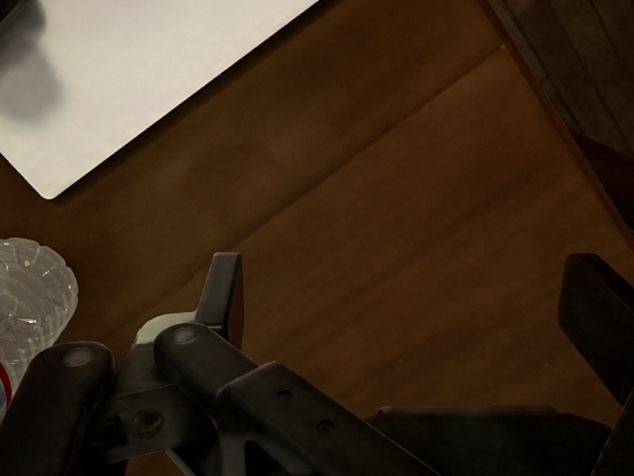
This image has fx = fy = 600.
(1) Where along the depth axis is point (346,384), counting from the camera in m? A rough figure will do.
Solution: 0.39 m
(2) Where along the depth axis is point (540,390), counting from the camera in m? A rough figure will do.
Solution: 0.40 m
(3) Where along the depth axis is point (290,48), counting from the camera in m? A rough figure will do.
Solution: 0.30 m
